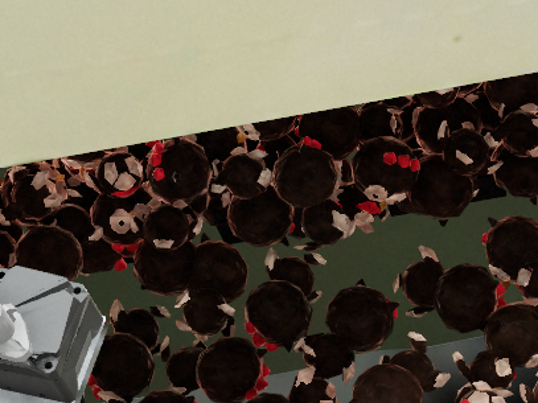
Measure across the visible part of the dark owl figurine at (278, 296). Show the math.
Real size ≈ 2.1 cm
Opposite edges: (253, 288), (313, 309)
Apparent size = √((313 − 253)² + (309 − 288)²) = 64 px
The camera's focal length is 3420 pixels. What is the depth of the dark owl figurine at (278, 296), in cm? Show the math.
Depth = focal length × real size / apparent size = 3420 × 2.1 / 64 = 112.2 cm
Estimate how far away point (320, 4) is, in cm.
92.8
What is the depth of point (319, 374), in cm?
114.2
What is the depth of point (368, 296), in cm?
114.3
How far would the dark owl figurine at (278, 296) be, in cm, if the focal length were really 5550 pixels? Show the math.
Depth = focal length × real size / apparent size = 5550 × 2.1 / 64 = 182.1 cm
